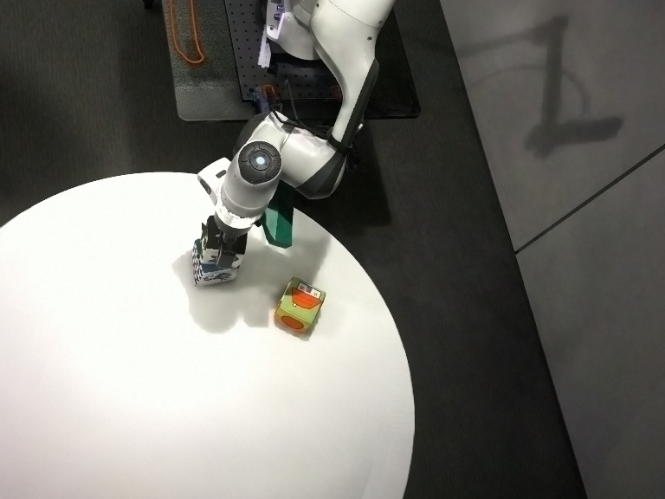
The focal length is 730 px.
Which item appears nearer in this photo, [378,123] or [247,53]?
[247,53]

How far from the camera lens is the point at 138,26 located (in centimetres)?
260.0

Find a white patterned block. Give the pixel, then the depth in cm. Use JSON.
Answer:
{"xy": [203, 269], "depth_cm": 147.0}

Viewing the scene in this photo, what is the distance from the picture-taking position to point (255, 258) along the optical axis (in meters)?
1.599

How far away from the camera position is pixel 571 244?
2373 mm

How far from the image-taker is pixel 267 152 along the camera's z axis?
45.27 inches

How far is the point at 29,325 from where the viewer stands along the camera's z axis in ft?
4.651

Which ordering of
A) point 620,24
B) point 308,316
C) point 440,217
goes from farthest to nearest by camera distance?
point 440,217 → point 620,24 → point 308,316

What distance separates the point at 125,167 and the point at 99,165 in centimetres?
8.4

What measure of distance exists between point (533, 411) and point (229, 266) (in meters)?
1.506

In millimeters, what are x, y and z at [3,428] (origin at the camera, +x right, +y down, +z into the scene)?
(-603, 328, 1341)

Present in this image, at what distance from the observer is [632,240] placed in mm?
2108

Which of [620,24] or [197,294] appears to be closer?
[197,294]

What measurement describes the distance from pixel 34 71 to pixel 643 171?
1.936m

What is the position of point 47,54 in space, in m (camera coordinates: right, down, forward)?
(-0.962, -0.658, 2.461)

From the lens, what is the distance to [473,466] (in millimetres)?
2347

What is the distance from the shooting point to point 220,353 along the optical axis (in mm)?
1502

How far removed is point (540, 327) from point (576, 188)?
1.750 feet
